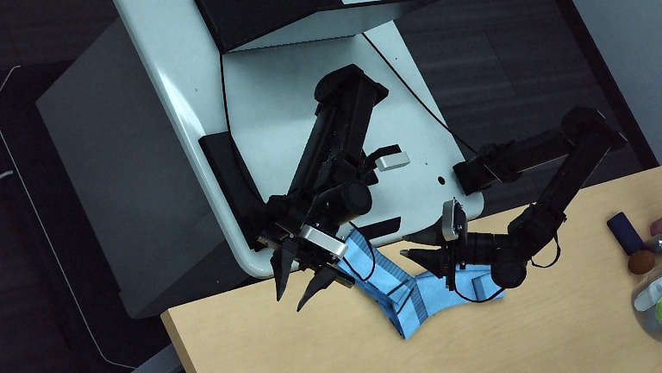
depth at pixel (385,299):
286 cm
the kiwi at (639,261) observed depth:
340 cm
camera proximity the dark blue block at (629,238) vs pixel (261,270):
pixel (261,270)
